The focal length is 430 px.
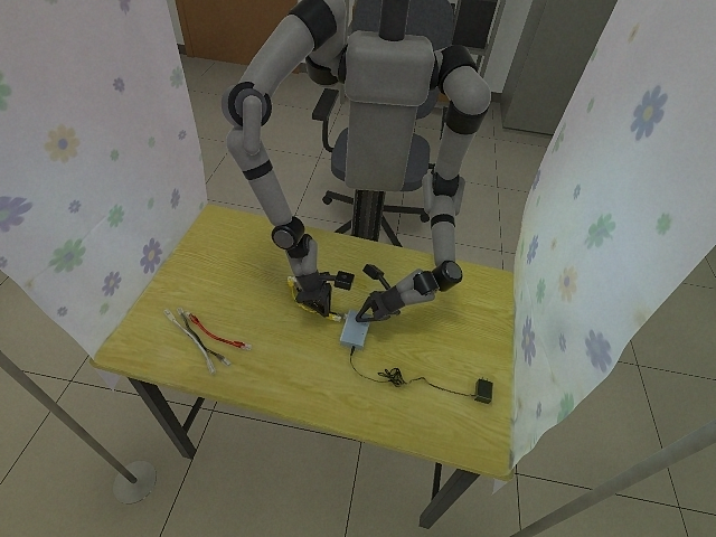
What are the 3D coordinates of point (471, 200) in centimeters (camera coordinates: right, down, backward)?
(71.6, -42.7, -270.3)

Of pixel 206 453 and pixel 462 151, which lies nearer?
pixel 462 151

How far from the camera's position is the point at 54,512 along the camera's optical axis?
143.5 cm

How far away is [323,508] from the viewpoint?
1502mm

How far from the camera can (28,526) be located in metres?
1.405

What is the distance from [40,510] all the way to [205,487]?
530mm

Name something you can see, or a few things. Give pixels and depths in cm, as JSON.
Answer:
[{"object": "blue-grey network switch", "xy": [359, 331], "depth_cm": 109.2}, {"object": "black power adapter", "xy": [483, 396], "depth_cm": 99.6}]

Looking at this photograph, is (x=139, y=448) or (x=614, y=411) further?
(x=614, y=411)

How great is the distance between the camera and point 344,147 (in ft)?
7.034

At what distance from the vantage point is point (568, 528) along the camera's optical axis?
4.973 ft

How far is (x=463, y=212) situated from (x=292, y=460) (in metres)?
1.724

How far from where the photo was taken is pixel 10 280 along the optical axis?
80.58 inches

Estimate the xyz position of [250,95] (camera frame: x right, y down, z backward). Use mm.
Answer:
(-210, -337, -836)

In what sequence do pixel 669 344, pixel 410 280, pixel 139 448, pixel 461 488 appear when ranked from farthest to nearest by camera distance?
pixel 669 344 > pixel 139 448 > pixel 461 488 > pixel 410 280

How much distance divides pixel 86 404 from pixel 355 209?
1304mm

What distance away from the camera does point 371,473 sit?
1.589 meters

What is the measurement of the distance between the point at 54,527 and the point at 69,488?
0.388ft

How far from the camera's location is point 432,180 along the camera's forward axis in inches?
45.88
